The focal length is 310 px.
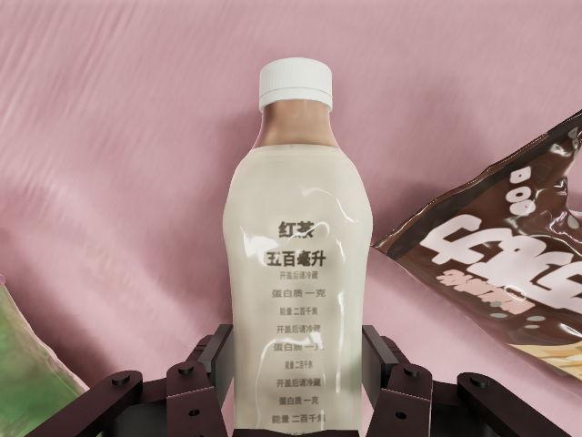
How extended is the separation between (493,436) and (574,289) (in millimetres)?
80

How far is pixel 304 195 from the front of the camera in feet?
0.35

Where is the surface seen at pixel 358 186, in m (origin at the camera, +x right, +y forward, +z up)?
(0.025, 0.115, 0.012)

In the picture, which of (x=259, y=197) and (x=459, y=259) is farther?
(x=459, y=259)

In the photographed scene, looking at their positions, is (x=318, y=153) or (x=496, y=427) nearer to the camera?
(x=496, y=427)

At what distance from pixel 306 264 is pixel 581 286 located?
11.7 centimetres

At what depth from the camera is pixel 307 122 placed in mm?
120

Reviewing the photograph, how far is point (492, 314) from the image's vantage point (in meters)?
0.14

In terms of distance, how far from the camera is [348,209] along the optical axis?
0.352ft

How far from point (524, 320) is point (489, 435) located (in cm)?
7.1

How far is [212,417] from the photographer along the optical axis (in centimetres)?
7.2

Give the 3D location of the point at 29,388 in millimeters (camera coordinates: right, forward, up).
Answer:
(-109, 130, -71)

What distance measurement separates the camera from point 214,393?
0.08 metres

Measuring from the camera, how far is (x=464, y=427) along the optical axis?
0.298 ft

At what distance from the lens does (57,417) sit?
0.08 metres

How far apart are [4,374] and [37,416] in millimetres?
22

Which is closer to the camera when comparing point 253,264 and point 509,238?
point 253,264

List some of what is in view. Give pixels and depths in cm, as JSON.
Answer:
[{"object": "milk tea bottle", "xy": [292, 184], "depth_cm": 10.7}]
